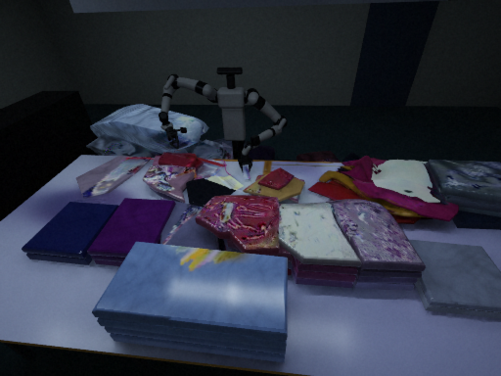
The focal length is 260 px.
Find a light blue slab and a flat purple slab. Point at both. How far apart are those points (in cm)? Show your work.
Light blue slab: pixel (198, 304), depth: about 90.9 cm
Flat purple slab: pixel (125, 225), depth: about 137.2 cm
Difference across the image: about 51.2 cm
Depth difference = 137.2 - 90.9 = 46.3 cm
Straight-line distance = sqrt(difference across the image^2 + depth difference^2) = sqrt(51.2^2 + 46.3^2) = 69.0 cm
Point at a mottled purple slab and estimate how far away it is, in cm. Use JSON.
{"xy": [375, 251], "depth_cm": 111.9}
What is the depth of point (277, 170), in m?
1.77
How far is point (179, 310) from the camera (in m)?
0.89
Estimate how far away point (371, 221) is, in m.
1.24
